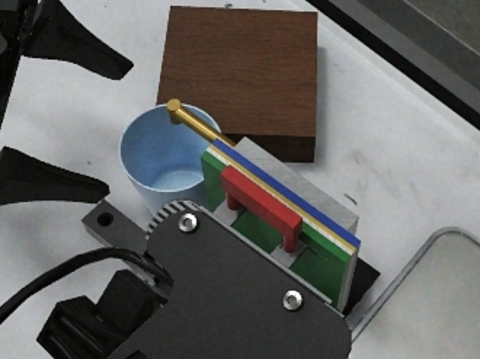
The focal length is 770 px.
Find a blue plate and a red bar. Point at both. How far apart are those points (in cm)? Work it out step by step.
Blue plate: at (285, 194), depth ≈ 49.5 cm
Red bar: at (253, 195), depth ≈ 46.3 cm
Difference in the image plane ≈ 1.7 cm
Depth difference = 49.5 - 46.3 = 3.2 cm
Total distance = √(difference in the image plane² + depth difference²) = √(1.7² + 3.2²) = 3.6 cm
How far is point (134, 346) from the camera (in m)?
0.249
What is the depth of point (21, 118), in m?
0.659
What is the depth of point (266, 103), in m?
0.629
